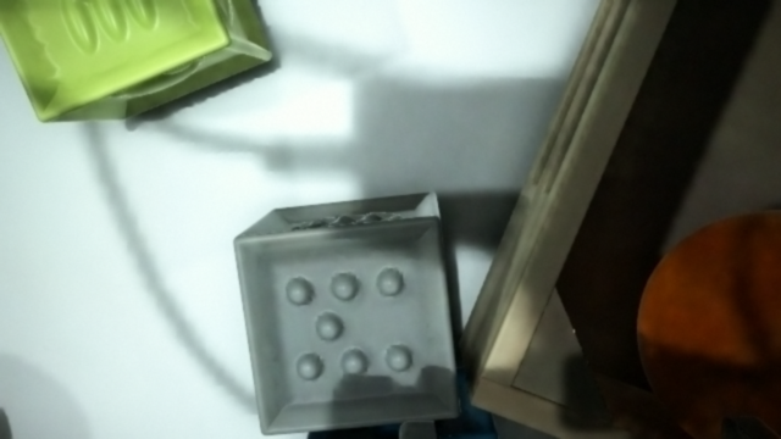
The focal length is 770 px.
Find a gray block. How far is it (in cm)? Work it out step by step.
Pixel: (375, 316)
Opposite edges: (245, 326), (449, 304)
Size in pixels = sqrt((449 - 245)^2 + (326 - 304)^2) = 205 px
Actual size: about 5.4 cm
Distance = focal length * actual size / size in pixels = 770 * 5.4 / 205 = 20.3 cm
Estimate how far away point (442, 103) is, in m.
0.244
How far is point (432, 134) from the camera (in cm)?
24.6
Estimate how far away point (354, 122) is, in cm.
24.6
